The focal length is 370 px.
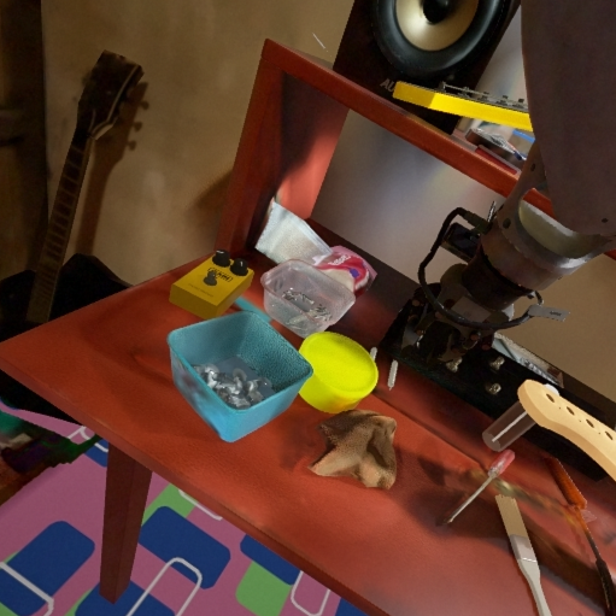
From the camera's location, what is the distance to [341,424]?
37.7 cm

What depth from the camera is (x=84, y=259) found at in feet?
2.950

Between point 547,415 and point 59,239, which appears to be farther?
point 59,239

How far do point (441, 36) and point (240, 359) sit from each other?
16.93 inches

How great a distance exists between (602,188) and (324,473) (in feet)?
1.011

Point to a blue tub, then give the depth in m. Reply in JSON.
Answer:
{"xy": [224, 339], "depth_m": 0.400}

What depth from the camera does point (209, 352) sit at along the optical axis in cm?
39.2

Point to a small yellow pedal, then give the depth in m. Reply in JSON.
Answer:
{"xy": [199, 297], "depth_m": 0.441}

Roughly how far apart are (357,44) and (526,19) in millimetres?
314

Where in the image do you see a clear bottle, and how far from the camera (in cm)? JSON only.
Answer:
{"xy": [518, 424], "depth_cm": 41.9}

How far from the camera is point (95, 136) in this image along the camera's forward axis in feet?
2.781

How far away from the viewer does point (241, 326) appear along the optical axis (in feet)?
1.339

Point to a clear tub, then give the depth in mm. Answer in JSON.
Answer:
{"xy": [298, 280], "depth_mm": 568}

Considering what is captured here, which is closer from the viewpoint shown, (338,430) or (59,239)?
(338,430)

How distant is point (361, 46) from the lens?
456mm

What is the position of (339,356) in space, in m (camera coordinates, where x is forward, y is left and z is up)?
(0.423, -0.038, -0.058)

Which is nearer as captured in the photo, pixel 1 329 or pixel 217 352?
pixel 217 352

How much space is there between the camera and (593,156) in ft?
0.689

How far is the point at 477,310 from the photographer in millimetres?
348

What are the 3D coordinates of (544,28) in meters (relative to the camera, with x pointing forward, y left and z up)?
(0.185, -0.117, 0.136)
